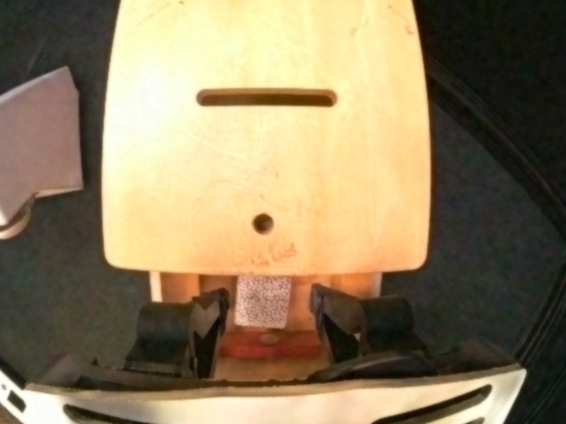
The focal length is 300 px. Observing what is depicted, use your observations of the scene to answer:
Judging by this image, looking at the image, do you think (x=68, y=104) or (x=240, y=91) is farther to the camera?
(x=68, y=104)

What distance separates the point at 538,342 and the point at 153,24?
0.48 meters

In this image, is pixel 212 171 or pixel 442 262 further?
pixel 442 262

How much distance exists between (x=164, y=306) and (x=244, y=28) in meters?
0.12

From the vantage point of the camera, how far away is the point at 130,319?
0.769ft

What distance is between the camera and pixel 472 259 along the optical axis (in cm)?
25.0

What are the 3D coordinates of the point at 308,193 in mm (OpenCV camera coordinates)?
(10, -8, 122)

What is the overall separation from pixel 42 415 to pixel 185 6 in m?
0.17

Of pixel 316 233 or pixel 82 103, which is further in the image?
pixel 82 103

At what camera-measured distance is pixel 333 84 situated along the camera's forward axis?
0.12 meters

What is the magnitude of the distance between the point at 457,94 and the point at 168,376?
0.897 ft

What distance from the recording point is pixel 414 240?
12.8 centimetres

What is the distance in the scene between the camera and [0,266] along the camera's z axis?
8.66 inches

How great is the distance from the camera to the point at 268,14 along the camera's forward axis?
11.3 cm

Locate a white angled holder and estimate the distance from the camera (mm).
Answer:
(45, 120), 160 mm

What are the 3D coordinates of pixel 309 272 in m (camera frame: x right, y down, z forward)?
(0.011, 0.026, 0.126)

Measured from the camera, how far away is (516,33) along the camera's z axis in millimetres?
129

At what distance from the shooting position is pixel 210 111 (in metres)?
0.12
